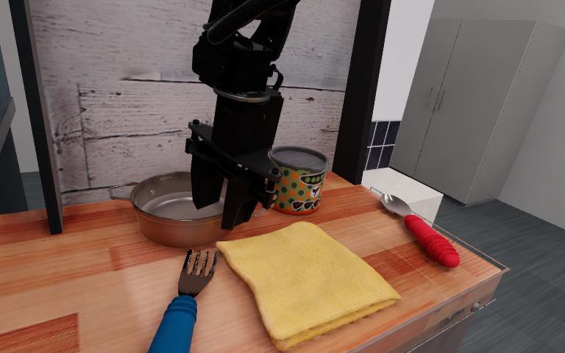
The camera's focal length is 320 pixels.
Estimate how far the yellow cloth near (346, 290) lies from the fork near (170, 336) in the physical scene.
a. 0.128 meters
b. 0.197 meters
a
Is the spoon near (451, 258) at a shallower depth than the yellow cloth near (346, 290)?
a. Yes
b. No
b
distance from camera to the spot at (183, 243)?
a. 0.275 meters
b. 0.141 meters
a
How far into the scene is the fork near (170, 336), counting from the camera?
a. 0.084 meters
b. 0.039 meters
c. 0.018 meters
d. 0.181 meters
d
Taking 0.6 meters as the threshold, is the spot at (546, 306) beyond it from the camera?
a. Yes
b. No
a
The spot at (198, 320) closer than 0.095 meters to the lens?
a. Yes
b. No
b
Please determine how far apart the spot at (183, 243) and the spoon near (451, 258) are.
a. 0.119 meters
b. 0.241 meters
b
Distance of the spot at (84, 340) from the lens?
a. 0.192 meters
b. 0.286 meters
a
